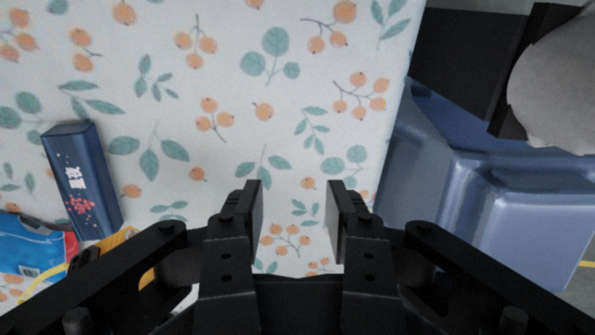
In the wrist camera frame, the gripper points at the surface at 234,1 by going up.
Measured from the fingertips in the gripper frame, the surface at 314,1 lies 2.6 cm right, 12.0 cm up and 30.6 cm forward.
To grasp the dark blue box at 91,180, the jaws have to slide left.
The distance from the fingertips to the surface at 183,115 is 34.9 cm.
The sideways correction needed to align the end effector with the surface at 234,1 is 6.8 cm left.
